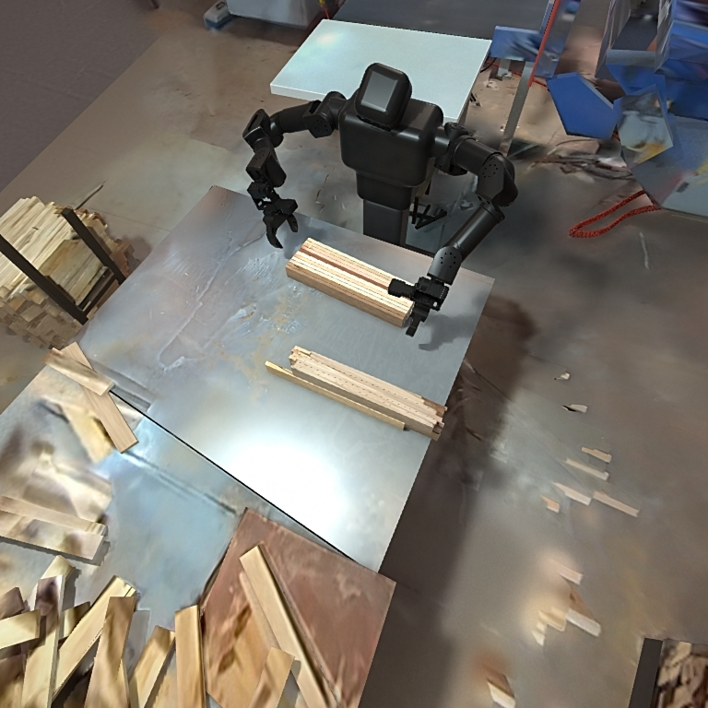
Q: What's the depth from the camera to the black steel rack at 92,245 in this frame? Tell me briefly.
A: Roughly 2.01 m from the viewpoint.
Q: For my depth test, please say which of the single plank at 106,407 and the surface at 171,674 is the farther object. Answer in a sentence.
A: I'd go with the single plank at 106,407.
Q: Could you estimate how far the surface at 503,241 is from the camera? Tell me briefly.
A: 2.69 m, roughly.
